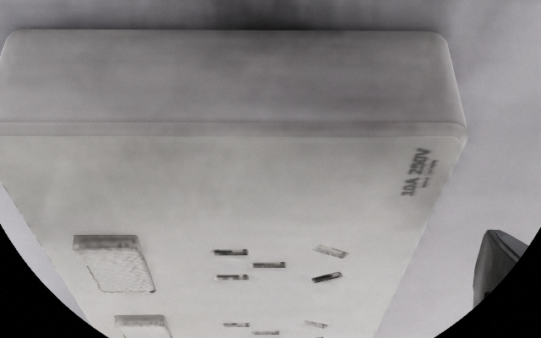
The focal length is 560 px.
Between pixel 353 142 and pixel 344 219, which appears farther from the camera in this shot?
pixel 344 219

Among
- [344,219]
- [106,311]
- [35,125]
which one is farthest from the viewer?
[106,311]

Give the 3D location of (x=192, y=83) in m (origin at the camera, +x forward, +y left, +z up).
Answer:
(0.100, 0.014, 0.015)

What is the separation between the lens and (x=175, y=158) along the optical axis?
0.100 metres

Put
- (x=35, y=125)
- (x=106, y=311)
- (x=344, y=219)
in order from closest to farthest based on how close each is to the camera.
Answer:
(x=35, y=125), (x=344, y=219), (x=106, y=311)

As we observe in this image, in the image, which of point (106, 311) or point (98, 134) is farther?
point (106, 311)

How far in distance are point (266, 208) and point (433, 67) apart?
42mm

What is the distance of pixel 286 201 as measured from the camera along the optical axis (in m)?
0.111

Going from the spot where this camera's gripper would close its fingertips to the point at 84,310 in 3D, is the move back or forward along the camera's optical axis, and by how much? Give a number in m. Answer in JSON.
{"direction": "forward", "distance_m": 0.041}

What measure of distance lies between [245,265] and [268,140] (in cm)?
4.7

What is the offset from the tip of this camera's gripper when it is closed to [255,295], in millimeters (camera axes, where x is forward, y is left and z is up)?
(35, -4, -15)

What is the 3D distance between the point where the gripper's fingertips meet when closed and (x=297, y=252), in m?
0.022

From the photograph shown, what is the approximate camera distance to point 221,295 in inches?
5.77

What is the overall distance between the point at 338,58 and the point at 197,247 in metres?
0.052

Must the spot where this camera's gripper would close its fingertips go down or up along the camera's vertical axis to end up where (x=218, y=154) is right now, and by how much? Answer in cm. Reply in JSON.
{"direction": "up", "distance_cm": 2.0}

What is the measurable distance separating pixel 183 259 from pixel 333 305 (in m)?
0.047

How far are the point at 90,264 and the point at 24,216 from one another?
0.071ft

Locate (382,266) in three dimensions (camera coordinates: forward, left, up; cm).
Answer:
(13.5, -2.7, -2.3)

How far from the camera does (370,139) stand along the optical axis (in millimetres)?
96

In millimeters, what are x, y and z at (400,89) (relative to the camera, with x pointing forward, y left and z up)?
(100, -23, 14)

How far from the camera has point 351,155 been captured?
0.100m

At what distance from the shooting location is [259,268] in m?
0.134

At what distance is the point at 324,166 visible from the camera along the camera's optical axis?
10.2cm

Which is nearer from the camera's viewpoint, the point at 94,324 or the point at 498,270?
the point at 498,270

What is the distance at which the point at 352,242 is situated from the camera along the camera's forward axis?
0.410ft

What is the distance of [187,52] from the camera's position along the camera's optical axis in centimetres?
10.5

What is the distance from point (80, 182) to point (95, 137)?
14mm
